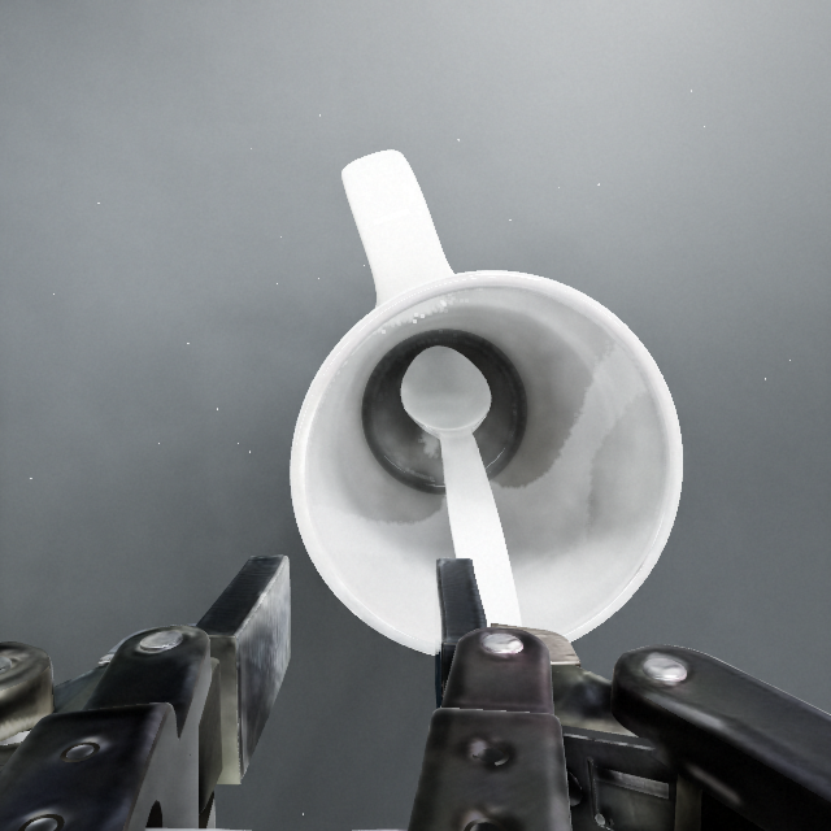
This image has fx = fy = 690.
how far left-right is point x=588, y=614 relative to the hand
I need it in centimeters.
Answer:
right 4.9 centimeters
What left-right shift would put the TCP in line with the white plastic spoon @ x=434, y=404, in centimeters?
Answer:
right 1.7 centimeters
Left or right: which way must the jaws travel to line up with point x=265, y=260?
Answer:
left
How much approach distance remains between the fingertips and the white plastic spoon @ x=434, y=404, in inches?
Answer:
4.8 inches
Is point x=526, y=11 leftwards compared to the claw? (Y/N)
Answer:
N
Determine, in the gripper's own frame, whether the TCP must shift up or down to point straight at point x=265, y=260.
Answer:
up
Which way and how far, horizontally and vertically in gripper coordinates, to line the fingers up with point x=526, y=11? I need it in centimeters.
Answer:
right 5.2 centimeters; up 17.2 centimeters
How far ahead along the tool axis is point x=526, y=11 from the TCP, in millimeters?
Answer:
147 millimeters
